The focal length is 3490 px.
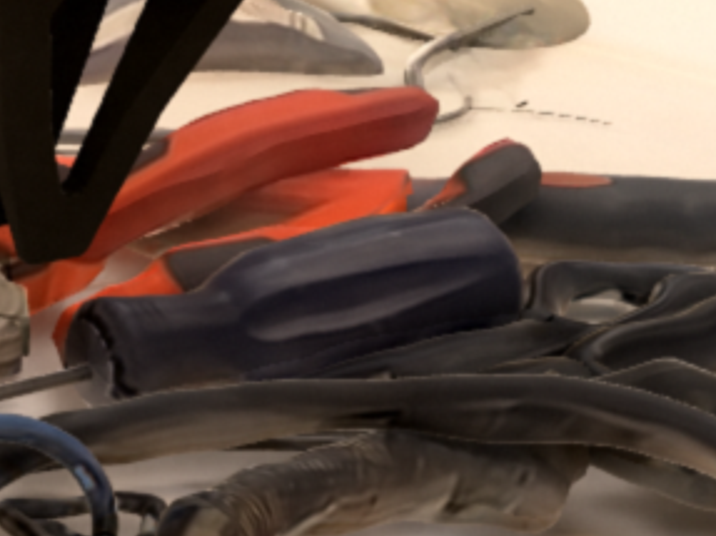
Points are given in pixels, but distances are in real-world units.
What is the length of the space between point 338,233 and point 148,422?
86 millimetres

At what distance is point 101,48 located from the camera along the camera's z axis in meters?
0.91

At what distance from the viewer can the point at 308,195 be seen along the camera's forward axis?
0.79m

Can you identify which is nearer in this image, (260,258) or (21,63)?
(21,63)

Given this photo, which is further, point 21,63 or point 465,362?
point 465,362

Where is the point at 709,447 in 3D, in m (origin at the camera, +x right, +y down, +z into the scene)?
(0.066, 0.034, 0.655)

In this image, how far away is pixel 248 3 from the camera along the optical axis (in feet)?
3.07

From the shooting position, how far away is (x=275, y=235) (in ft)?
2.46

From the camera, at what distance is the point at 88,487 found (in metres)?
0.64

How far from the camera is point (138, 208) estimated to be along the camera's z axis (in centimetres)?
75.7

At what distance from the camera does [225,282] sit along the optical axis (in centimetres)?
71.2

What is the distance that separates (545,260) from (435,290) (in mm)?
79

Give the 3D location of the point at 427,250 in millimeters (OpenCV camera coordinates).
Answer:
(15, -4, 735)

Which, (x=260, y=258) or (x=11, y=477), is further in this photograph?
(x=260, y=258)

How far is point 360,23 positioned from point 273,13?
0.133 feet

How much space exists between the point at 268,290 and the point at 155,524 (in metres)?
0.08

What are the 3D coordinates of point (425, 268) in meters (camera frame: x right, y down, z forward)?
(0.014, 0.000, 0.732)

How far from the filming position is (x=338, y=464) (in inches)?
25.69

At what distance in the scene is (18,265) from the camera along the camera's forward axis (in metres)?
0.73

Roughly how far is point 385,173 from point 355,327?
89 millimetres

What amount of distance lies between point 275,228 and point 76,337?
0.227 ft
